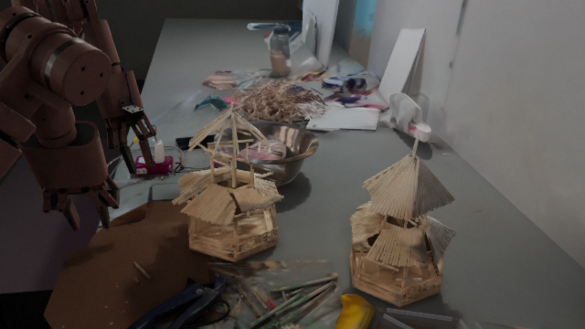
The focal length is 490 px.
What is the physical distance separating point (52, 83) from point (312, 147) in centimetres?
85.2

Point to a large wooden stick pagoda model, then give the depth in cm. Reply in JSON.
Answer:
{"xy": [242, 231], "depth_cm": 104.3}

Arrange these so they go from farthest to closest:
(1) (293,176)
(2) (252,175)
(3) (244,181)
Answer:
(1) (293,176) > (3) (244,181) > (2) (252,175)

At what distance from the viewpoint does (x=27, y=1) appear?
41.02 inches

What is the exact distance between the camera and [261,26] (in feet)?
6.284

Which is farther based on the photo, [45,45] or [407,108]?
[407,108]

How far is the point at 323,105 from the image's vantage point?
1752mm

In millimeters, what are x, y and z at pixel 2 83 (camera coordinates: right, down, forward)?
(-251, -70, 420)

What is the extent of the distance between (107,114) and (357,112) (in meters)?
1.004

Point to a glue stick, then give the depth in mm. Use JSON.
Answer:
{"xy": [416, 313], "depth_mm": 853}

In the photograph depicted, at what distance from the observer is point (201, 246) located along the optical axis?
3.217ft

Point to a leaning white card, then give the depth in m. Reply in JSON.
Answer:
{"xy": [393, 71], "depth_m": 1.894}

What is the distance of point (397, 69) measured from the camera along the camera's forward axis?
186.2 cm

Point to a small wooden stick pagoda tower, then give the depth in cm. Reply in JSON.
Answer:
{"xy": [398, 234], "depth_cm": 85.8}

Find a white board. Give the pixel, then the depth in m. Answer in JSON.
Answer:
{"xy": [334, 120], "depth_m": 1.680}

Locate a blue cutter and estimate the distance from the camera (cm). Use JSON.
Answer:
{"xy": [197, 303], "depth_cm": 83.2}

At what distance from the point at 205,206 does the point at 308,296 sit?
0.851 ft

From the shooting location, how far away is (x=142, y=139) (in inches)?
40.17

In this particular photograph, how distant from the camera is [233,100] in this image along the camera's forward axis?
1.818m

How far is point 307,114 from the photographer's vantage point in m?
1.660

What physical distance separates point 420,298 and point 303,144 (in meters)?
0.557

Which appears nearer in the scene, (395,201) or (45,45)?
(45,45)

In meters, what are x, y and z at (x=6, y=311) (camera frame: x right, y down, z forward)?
(-0.700, 0.359, 1.192)
